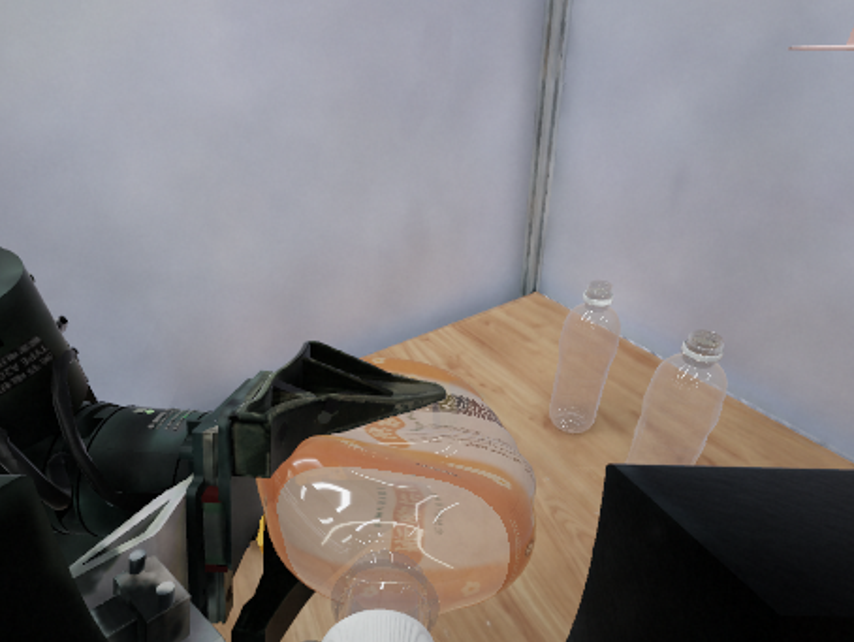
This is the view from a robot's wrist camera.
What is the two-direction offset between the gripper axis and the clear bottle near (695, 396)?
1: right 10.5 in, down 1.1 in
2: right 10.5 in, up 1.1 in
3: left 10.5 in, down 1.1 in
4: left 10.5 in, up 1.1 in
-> 1: right 10.5 in, down 1.1 in
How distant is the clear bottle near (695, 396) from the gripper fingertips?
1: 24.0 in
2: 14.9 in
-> 2: 14.9 in
